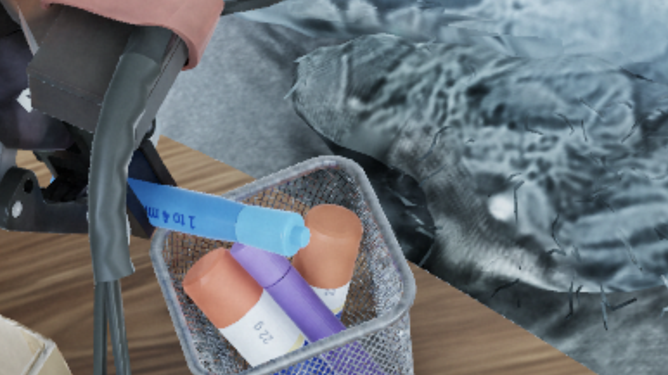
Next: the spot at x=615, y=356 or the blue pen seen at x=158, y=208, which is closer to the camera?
the blue pen seen at x=158, y=208

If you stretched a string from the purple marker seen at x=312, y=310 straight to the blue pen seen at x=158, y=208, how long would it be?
94 millimetres

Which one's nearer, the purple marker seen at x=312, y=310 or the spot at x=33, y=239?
the purple marker seen at x=312, y=310

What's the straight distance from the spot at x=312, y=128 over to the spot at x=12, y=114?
905 millimetres

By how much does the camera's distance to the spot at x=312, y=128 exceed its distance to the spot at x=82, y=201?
852 millimetres

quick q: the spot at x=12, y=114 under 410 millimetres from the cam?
nope

